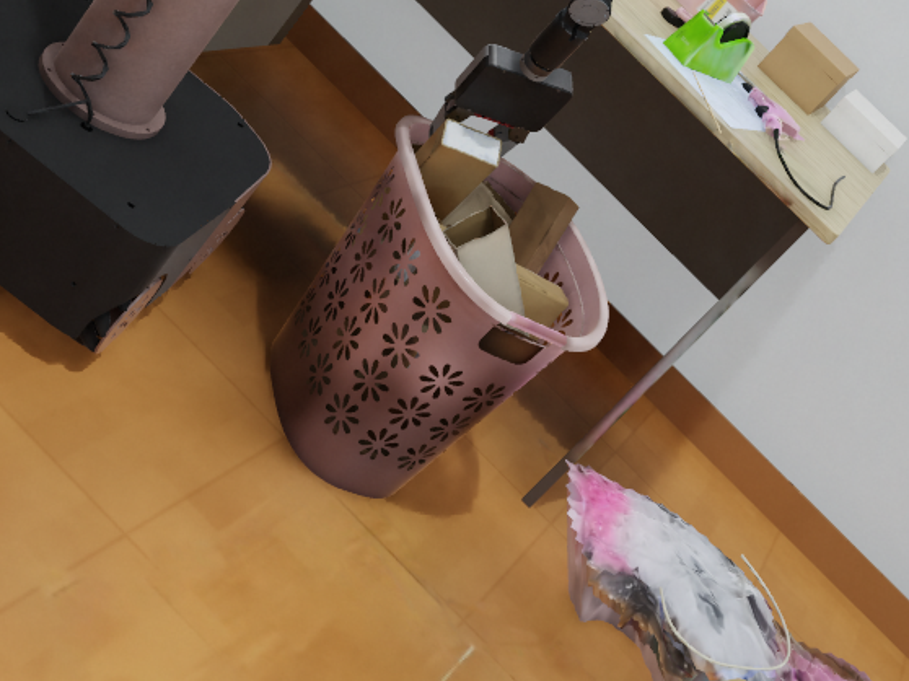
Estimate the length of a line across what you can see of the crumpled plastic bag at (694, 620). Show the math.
True size: about 41.4 cm
Edges: (567, 539), (775, 671)
Size in pixels = sqrt((775 - 567)^2 + (671 - 539)^2) = 246 px
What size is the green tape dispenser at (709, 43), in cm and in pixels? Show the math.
True size: about 11.4 cm
Edges: (692, 70), (729, 14)
Size in pixels = sqrt((729 - 692)^2 + (70 - 14)^2) = 67 px
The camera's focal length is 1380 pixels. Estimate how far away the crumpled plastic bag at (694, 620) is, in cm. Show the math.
Distance = focal length * true size / size in pixels = 1380 * 41.4 / 246 = 232.2 cm
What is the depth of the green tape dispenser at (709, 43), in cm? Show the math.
Distance = focal length * true size / size in pixels = 1380 * 11.4 / 67 = 234.8 cm
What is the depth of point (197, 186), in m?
2.011
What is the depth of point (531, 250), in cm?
226.1
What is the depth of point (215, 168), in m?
2.081
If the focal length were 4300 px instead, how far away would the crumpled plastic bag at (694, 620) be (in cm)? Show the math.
Distance = focal length * true size / size in pixels = 4300 * 41.4 / 246 = 723.7 cm
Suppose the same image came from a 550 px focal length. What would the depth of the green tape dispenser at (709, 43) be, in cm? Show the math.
Distance = focal length * true size / size in pixels = 550 * 11.4 / 67 = 93.6 cm
